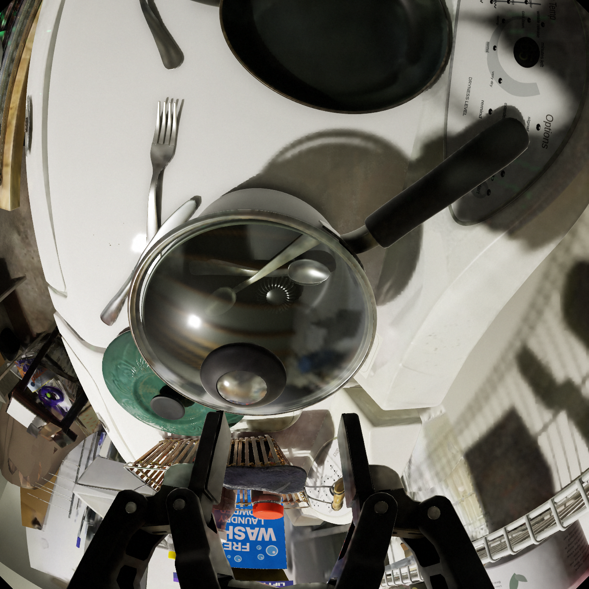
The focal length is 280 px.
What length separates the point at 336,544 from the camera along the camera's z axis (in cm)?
85.1

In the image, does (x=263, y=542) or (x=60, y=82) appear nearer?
(x=60, y=82)

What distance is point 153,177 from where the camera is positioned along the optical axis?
0.241 metres

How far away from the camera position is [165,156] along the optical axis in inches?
9.28

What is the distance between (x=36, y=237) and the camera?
1.081 feet

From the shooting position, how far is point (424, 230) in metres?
0.256

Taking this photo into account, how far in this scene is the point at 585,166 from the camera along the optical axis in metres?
0.114

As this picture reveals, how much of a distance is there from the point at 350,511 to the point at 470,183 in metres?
0.553

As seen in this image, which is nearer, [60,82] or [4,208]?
[60,82]

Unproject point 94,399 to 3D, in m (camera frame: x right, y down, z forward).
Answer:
(-0.455, 0.239, 0.495)

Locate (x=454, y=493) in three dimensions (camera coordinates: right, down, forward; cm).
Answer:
(42.0, 52.3, 52.2)

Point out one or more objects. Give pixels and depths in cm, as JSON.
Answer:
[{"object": "black saucepan", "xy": [495, 147], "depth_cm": 12.6}, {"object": "dark cloth", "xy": [233, 476], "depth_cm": 37.0}, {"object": "glass lid", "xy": [270, 295], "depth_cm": 16.4}, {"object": "brown basket", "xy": [172, 442], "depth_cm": 46.6}]

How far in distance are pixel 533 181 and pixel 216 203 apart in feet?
0.883

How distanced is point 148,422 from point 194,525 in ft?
1.409

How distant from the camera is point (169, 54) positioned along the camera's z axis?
0.180m

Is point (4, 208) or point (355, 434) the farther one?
point (4, 208)

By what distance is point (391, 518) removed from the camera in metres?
0.066

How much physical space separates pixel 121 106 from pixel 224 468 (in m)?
0.320
